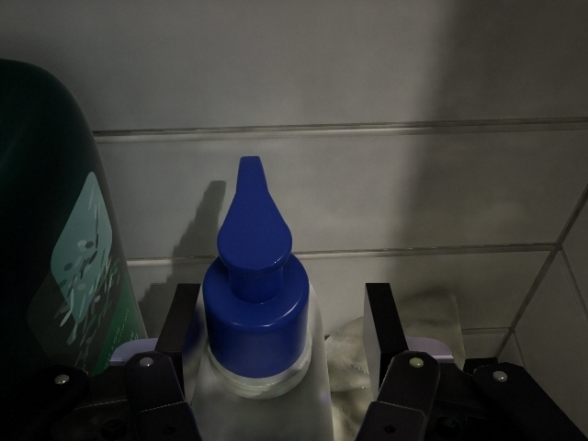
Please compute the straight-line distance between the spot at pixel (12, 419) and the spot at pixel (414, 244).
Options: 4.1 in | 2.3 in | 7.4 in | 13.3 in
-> 7.4 in
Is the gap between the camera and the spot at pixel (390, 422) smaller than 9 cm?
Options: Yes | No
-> No
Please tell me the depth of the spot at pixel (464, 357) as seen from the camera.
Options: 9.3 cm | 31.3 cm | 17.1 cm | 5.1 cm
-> 31.3 cm
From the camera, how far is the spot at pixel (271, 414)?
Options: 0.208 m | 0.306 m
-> 0.208 m
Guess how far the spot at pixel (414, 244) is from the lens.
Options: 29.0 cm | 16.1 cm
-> 29.0 cm
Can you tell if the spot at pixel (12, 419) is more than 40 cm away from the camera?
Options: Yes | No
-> No
